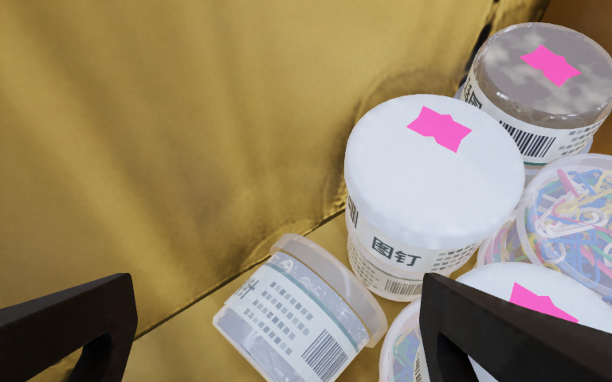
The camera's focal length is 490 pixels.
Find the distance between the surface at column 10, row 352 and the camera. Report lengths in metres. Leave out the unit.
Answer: 0.068
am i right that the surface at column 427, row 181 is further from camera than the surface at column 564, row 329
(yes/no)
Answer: yes
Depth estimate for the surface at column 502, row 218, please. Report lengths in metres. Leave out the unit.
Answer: 0.147
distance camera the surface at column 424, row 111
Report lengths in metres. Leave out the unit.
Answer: 0.168
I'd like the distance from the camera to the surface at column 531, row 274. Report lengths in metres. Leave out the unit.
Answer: 0.141
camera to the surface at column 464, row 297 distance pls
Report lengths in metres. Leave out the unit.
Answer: 0.084
